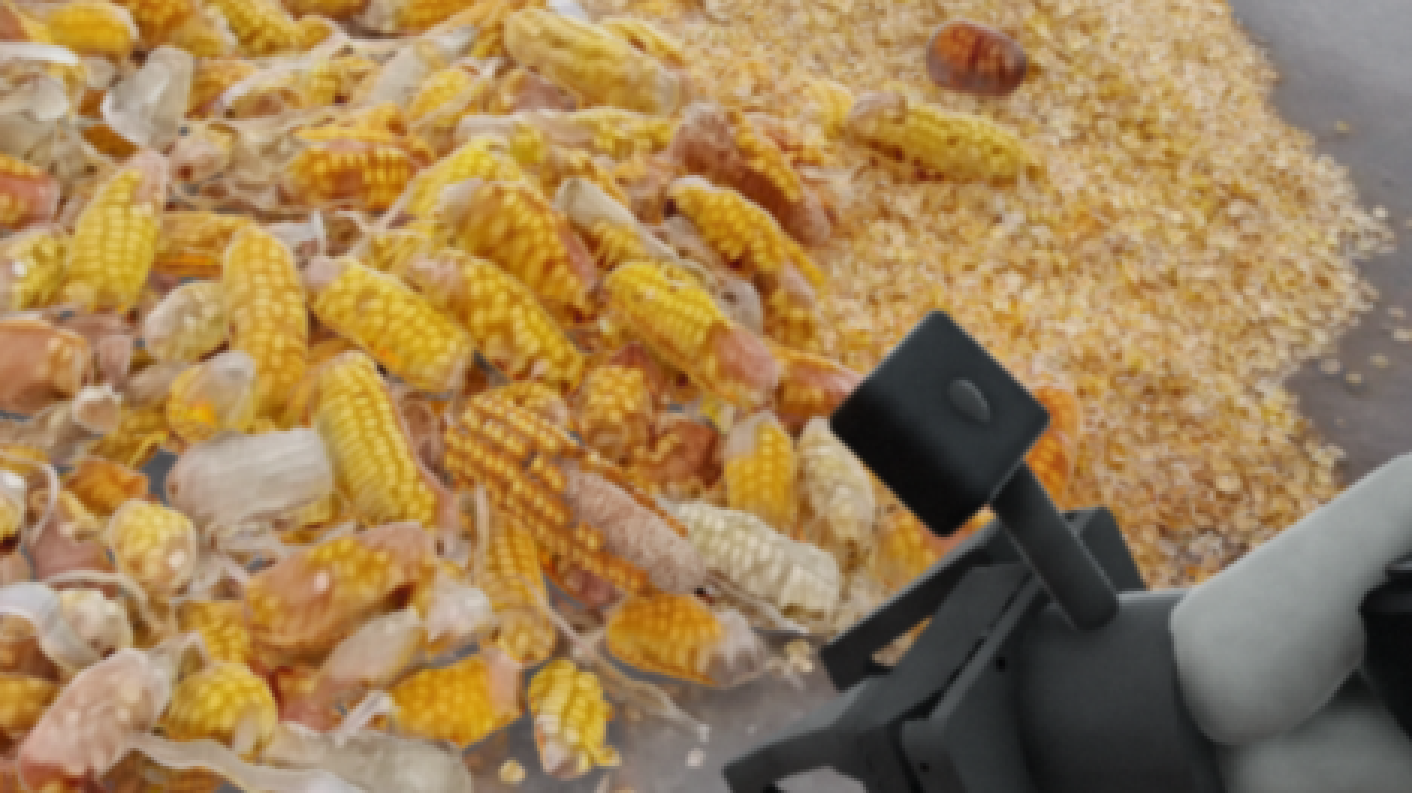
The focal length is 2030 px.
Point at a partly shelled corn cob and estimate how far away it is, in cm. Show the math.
Pixel: (532, 453)
Opposite edges: (458, 422), (699, 586)
Apparent span = √((699 - 458)² + (586 - 422)²) = 292 px
Real span ≈ 11.4 cm
Depth = focal length × real span / apparent span = 2030 × 11.4 / 292 = 79.3 cm
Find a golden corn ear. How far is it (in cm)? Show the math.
Pixel: (740, 227)
Opposite edges: (669, 184), (820, 293)
Apparent span = √((820 - 669)² + (293 - 184)²) = 186 px
Real span ≈ 8.3 cm
Depth = focal length × real span / apparent span = 2030 × 8.3 / 186 = 90.6 cm
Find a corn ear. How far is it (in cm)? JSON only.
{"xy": [233, 399], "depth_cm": 75.4}
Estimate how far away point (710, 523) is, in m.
0.783
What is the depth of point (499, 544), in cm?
77.0
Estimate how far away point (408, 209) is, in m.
0.874
